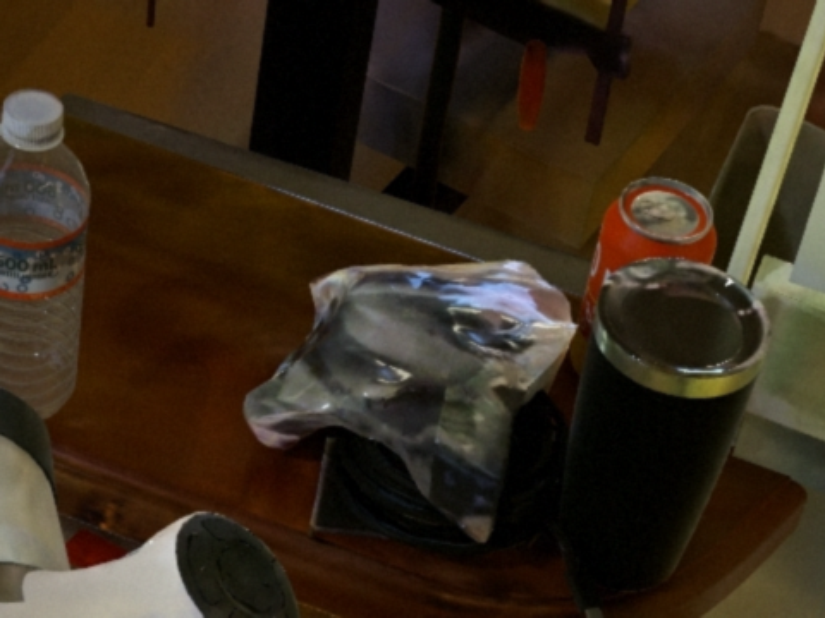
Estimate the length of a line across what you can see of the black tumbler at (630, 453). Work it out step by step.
Actual size ≈ 8.0 cm
Opposite edges: (569, 435), (716, 479)
Size in pixels = √((716 − 569)² + (479 − 435)²) = 153 px
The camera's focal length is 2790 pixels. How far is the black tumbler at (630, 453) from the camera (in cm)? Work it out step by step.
Distance from the camera = focal length × actual size ÷ size in pixels = 2790 × 8.0 ÷ 153 = 145.9 cm
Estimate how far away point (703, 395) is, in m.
1.380
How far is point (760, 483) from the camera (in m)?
1.575
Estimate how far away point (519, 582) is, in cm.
148.4
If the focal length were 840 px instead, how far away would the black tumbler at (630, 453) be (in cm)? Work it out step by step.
Distance from the camera = focal length × actual size ÷ size in pixels = 840 × 8.0 ÷ 153 = 43.9 cm
